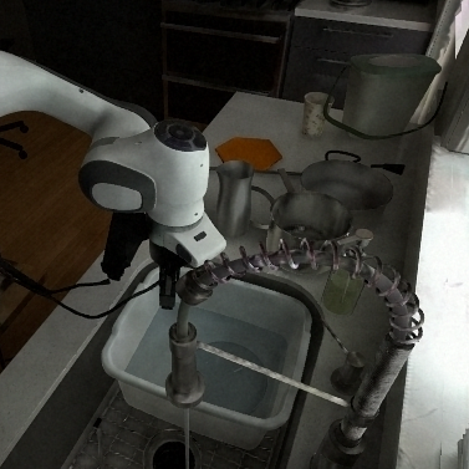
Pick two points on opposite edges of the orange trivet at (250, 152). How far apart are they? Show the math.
Physical size ≈ 19.6 cm
Endpoints: (215, 148), (282, 157)
Apparent size = √((282 - 215)² + (157 - 148)²) = 68 px
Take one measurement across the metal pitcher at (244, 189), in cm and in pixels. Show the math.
Physical size ≈ 17.0 cm
Endpoints: (244, 161), (244, 235)
Apparent size = 235 - 161 = 74 px
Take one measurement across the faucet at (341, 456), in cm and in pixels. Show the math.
Physical size ≈ 5.3 cm
Endpoints: (318, 448), (355, 462)
Apparent size = √((355 - 318)² + (462 - 448)²) = 40 px
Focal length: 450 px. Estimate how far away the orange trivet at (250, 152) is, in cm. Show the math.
Distance from the camera = focal length · physical size / apparent size = 450 · 19.6 / 68 = 129.7 cm
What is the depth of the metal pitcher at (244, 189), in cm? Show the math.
Distance from the camera = focal length · physical size / apparent size = 450 · 17.0 / 74 = 103.4 cm
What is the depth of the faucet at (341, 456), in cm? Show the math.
Distance from the camera = focal length · physical size / apparent size = 450 · 5.3 / 40 = 59.6 cm
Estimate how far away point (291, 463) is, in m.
0.676
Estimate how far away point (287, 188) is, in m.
1.021
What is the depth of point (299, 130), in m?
1.418
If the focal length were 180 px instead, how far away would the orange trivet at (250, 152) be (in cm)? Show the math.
Distance from the camera = focal length · physical size / apparent size = 180 · 19.6 / 68 = 51.9 cm
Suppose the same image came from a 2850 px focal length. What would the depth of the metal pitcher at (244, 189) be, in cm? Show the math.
Distance from the camera = focal length · physical size / apparent size = 2850 · 17.0 / 74 = 654.7 cm
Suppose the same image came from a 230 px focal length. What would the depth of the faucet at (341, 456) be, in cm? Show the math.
Distance from the camera = focal length · physical size / apparent size = 230 · 5.3 / 40 = 30.5 cm
